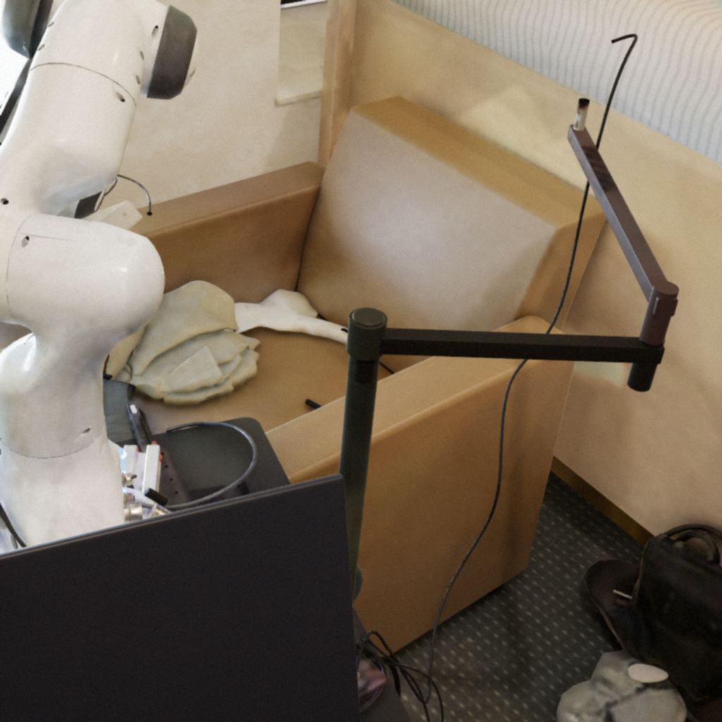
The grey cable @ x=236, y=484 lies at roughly 1.29 m from the camera.
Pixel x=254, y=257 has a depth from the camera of 2.15 m.
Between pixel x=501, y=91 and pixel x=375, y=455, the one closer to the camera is pixel x=375, y=455.
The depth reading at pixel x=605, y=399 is 2.01 m.
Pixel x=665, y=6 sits 1.68 m from the camera.
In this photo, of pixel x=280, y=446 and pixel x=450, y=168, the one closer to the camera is pixel x=280, y=446.
